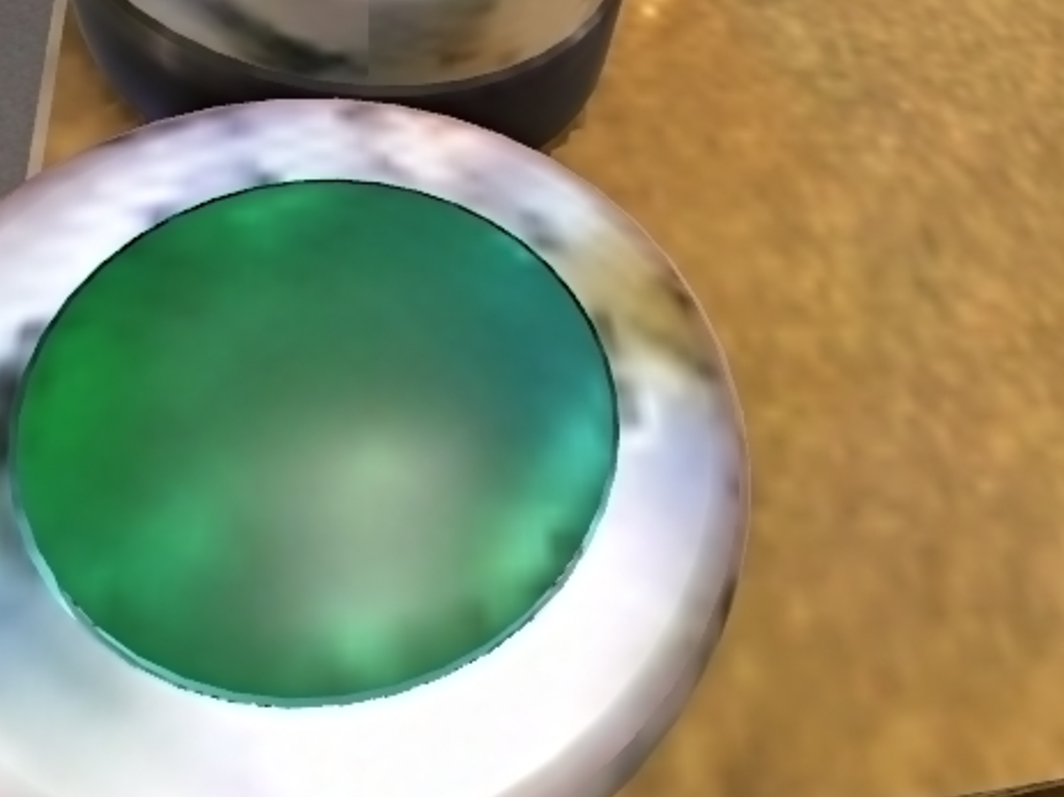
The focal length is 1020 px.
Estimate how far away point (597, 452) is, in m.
0.080
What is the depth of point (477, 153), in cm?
9.4
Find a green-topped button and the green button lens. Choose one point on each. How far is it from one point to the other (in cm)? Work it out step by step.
Green-topped button: pixel (470, 761), depth ≈ 6.7 cm
Green button lens: pixel (222, 464), depth ≈ 7.0 cm
Difference across the image ≈ 2.6 cm
Depth difference = 7.0 - 6.7 = 0.3 cm
Straight-line distance = √(difference across the image² + depth difference²) = √(2.6² + 0.3²) = 2.6 cm
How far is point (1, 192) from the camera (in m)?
1.447
